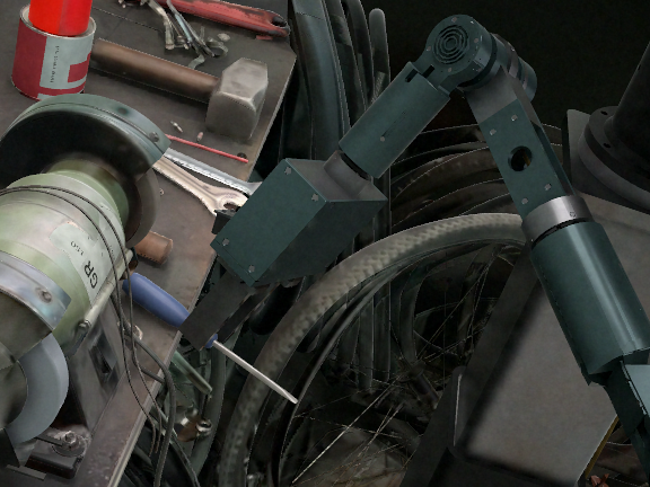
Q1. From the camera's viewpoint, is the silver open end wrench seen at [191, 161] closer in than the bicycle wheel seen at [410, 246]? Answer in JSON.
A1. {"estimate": true}

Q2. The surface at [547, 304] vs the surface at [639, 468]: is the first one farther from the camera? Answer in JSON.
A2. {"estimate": false}

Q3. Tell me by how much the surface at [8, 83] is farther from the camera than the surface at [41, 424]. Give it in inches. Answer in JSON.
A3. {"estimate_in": 17.7}

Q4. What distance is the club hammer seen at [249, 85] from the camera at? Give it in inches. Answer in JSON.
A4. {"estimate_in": 44.8}

